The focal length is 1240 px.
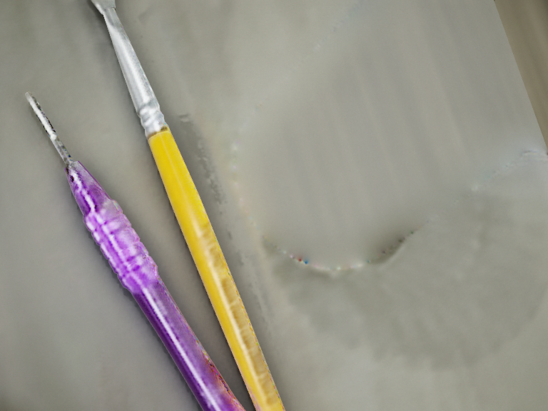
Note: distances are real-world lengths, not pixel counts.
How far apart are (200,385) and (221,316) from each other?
21 millimetres

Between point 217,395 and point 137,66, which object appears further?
point 137,66

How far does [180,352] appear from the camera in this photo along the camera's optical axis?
0.327 meters

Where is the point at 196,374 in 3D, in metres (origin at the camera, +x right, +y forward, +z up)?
(-0.020, 0.326, -0.045)

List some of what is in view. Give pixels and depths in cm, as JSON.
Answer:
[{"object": "yellow paintbrush", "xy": [237, 313], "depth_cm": 33.7}]

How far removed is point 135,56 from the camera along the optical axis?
353mm

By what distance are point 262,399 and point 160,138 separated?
7.8 cm

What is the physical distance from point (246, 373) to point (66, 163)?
0.247 feet

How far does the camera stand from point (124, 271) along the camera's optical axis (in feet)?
1.080

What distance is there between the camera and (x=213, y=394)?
325mm

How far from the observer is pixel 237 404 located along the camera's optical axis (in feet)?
1.074

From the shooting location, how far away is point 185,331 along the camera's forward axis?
12.94 inches

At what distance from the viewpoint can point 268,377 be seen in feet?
1.099

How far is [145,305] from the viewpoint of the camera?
329mm

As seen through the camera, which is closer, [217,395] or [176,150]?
[217,395]

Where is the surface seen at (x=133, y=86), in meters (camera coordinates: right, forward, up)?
(-0.040, 0.350, 0.034)
